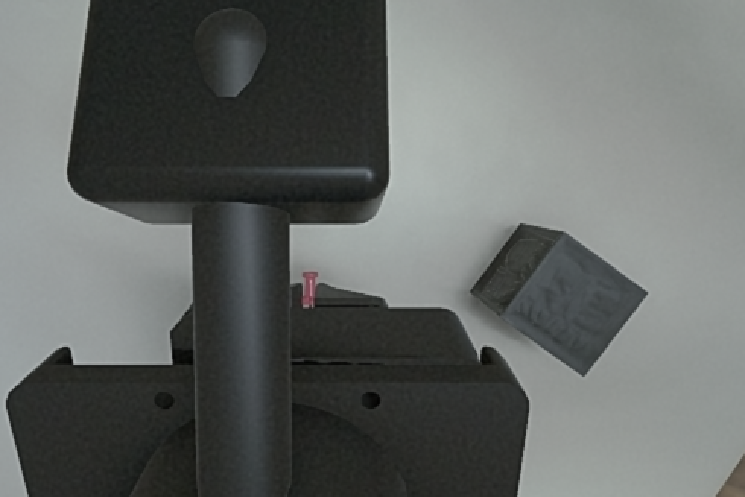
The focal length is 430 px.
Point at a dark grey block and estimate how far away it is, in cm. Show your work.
Location: (561, 295)
Endpoints: (527, 335), (589, 250)
Size in the image = sqrt((589 - 527)^2 + (335 - 250)^2) = 105 px
Physical size: about 5.3 cm
Depth = focal length * physical size / size in the image = 430 * 5.3 / 105 = 21.7 cm
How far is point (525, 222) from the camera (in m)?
0.266
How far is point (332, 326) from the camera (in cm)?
10.3
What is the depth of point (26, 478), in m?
0.088
